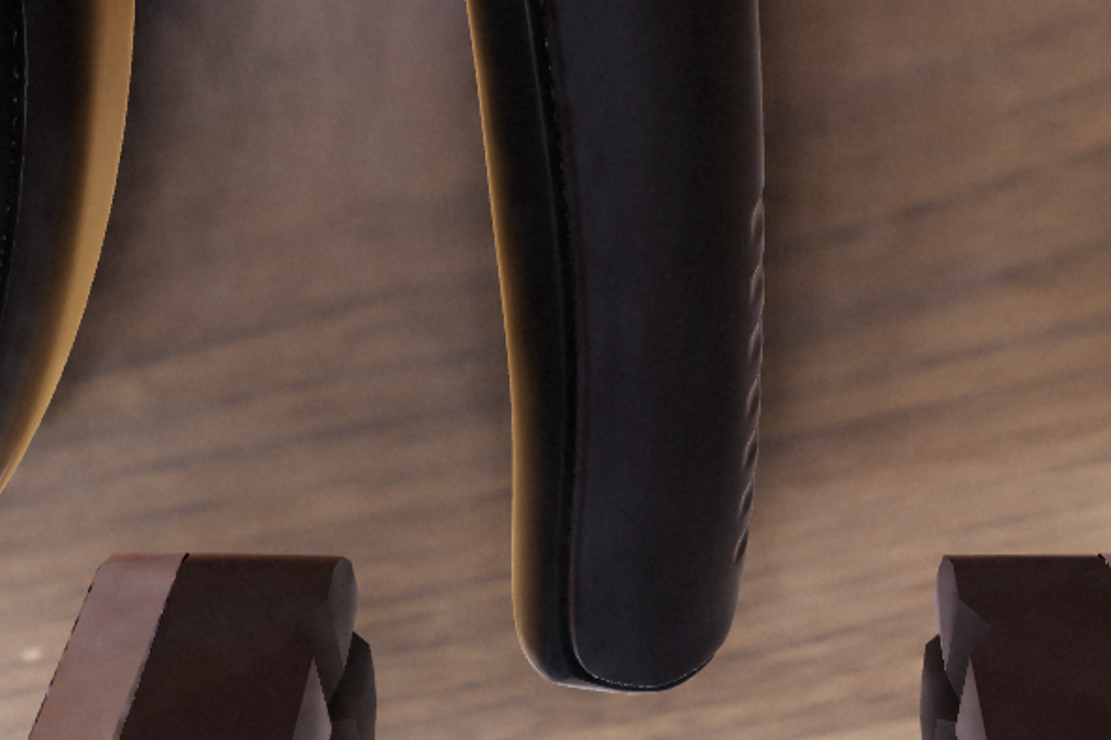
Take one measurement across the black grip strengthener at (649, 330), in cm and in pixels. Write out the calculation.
Physical size ≈ 1.9 cm
Edge pixels: (506, 337), (762, 325)
Size in the image = √((762 - 506)² + (337 - 325)²) = 256 px
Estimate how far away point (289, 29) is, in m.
0.12
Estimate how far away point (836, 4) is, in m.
0.11
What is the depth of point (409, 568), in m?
0.15
